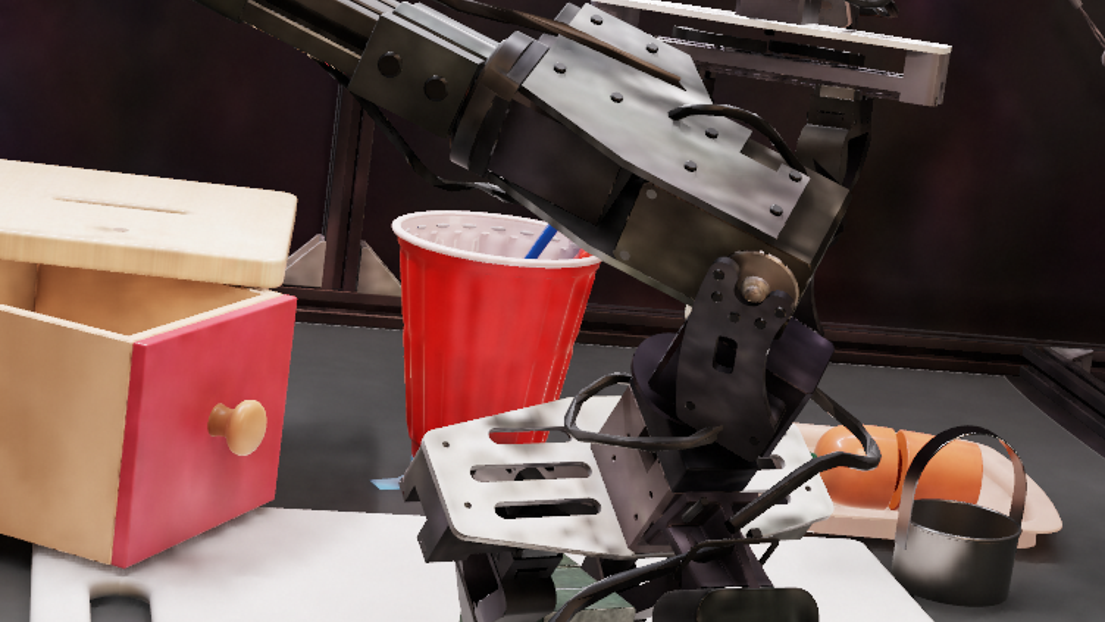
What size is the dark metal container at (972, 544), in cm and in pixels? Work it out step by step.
Physical size ≈ 7.8 cm
Edge pixels: (946, 603), (975, 426)
Apparent size = √((975 − 946)² + (603 − 426)²) = 179 px
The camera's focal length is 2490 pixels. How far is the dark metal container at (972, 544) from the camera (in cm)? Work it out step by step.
Distance = focal length × physical size / apparent size = 2490 × 7.8 / 179 = 108.5 cm
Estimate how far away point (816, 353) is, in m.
0.805
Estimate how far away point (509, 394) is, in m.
1.107
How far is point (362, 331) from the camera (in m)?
1.397
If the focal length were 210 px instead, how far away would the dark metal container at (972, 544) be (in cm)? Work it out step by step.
Distance = focal length × physical size / apparent size = 210 × 7.8 / 179 = 9.2 cm
